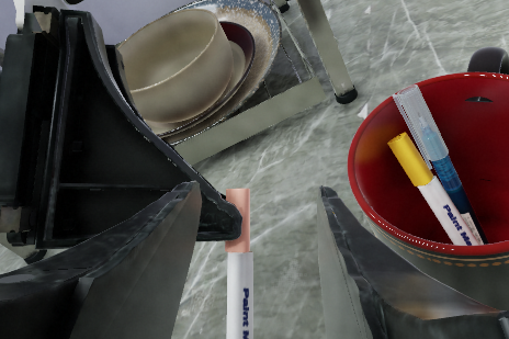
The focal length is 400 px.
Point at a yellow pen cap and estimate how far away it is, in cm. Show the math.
Location: (411, 155)
Edges: (396, 136), (426, 184)
Size in the image = √((426 - 396)² + (184 - 136)²) = 57 px
True size ≈ 3.1 cm
Distance from the camera = focal length · true size / size in the image = 400 · 3.1 / 57 = 21.8 cm
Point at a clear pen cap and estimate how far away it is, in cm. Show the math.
Location: (409, 99)
Edges: (403, 88), (439, 160)
Size in the image = √((439 - 403)² + (160 - 88)²) = 80 px
True size ≈ 4.5 cm
Distance from the camera = focal length · true size / size in the image = 400 · 4.5 / 80 = 22.5 cm
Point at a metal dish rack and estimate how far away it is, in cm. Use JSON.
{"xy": [334, 66], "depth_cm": 40.5}
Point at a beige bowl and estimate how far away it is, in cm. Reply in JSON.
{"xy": [165, 68], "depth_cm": 52.1}
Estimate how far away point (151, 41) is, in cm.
50.5
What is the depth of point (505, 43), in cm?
40.2
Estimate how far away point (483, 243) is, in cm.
23.7
